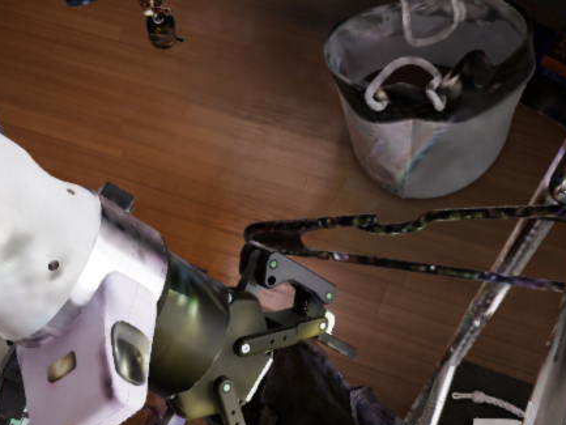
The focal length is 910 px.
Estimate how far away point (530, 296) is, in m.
2.093
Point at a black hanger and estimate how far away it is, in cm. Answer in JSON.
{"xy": [290, 232], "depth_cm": 63.7}
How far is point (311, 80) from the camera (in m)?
2.324
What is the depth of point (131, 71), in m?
2.391
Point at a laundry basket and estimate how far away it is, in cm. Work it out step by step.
Location: (450, 139)
Opposite edges: (341, 99), (518, 99)
Span in the image = 518 - 341 = 177 px
True span ≈ 38.3 cm
Depth = focal length · true span / span in the image = 910 · 38.3 / 177 = 196.9 cm
